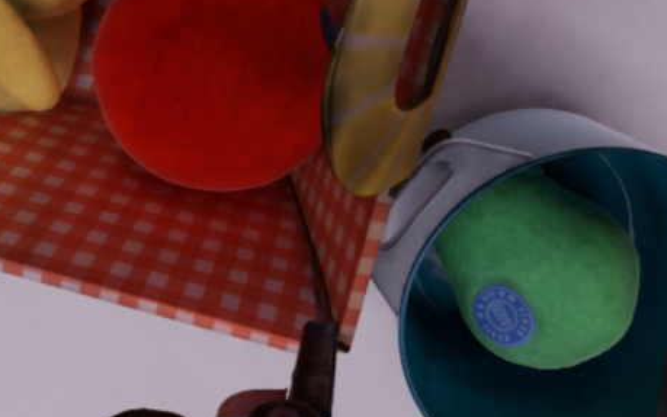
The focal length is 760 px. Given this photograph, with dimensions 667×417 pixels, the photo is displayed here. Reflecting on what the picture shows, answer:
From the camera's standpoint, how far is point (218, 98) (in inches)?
8.21

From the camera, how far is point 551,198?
10.37 inches

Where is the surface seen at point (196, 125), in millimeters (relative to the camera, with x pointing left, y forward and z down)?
(38, 212, -23)

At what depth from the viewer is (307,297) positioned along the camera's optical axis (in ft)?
0.73

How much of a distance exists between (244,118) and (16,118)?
96 millimetres

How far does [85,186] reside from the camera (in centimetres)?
23.6

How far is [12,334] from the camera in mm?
320

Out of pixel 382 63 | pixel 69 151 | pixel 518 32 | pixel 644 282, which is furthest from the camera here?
pixel 644 282

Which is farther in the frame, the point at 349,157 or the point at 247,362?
the point at 247,362

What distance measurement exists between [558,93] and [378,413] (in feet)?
0.51

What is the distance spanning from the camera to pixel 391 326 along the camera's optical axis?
32.3cm

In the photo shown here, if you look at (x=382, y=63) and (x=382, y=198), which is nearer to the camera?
(x=382, y=63)

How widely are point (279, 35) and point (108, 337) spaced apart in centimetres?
16.9

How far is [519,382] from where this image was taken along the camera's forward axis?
0.31m

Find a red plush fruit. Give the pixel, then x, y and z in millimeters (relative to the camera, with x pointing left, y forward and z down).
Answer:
(218, 39), at (32, 207, -46)

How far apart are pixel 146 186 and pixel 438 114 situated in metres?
0.12

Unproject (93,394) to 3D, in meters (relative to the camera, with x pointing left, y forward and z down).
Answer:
(0.104, 0.330, 0.080)

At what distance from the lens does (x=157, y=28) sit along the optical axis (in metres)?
0.21
